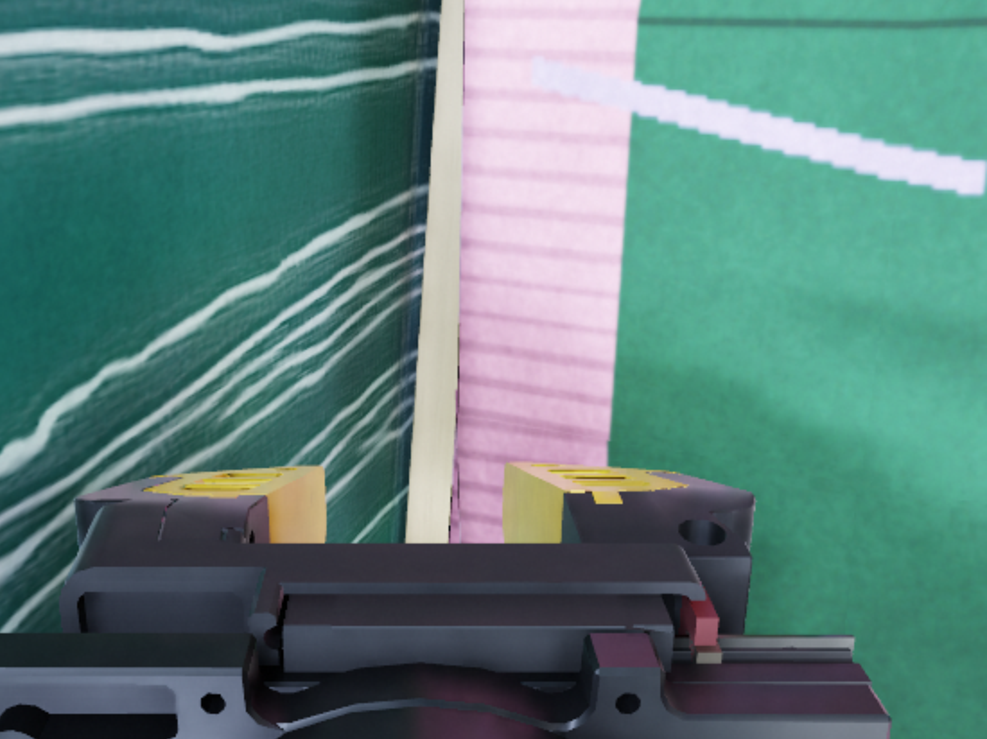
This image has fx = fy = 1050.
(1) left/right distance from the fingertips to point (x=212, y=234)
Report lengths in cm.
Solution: 4.0cm to the left, roughly.
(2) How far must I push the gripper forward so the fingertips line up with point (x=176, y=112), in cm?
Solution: 0.9cm more.
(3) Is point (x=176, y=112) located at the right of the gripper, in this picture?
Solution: No
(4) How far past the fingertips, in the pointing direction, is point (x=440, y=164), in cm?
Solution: That'd be 10.2cm.
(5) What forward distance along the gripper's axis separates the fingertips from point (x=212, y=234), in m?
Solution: Roughly 0.020m ahead of the tips.
